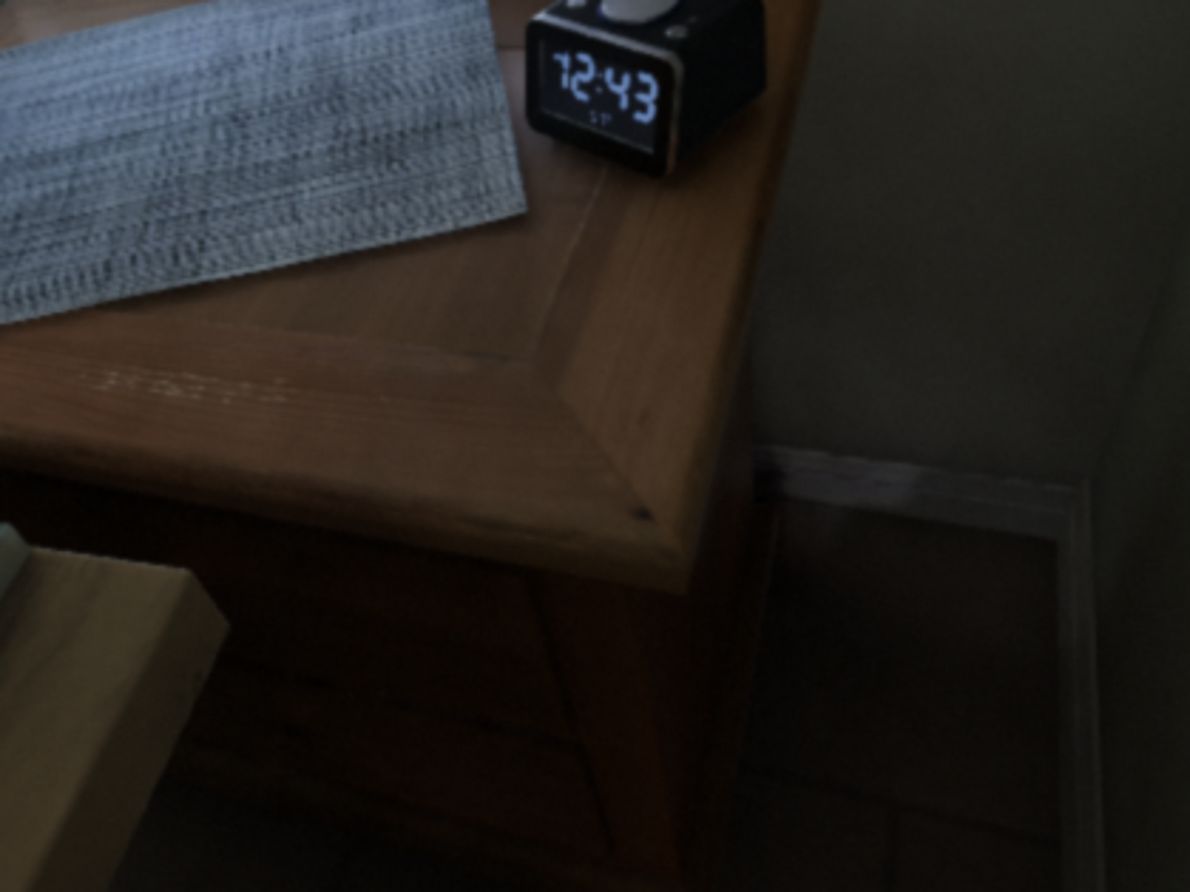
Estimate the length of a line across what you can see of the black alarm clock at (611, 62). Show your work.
Actual size ≈ 12.4 cm
Opposite edges: (525, 41), (757, 98)
Size in the image = √((757 - 525)² + (98 - 41)²) = 239 px
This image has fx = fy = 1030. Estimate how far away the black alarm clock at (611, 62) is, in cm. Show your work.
Distance = focal length × actual size / size in the image = 1030 × 12.4 / 239 = 53.4 cm
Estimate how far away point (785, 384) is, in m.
1.01
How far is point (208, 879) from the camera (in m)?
0.96
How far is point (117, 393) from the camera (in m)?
0.49
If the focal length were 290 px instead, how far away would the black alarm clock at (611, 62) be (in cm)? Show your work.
Distance = focal length × actual size / size in the image = 290 × 12.4 / 239 = 15.0 cm
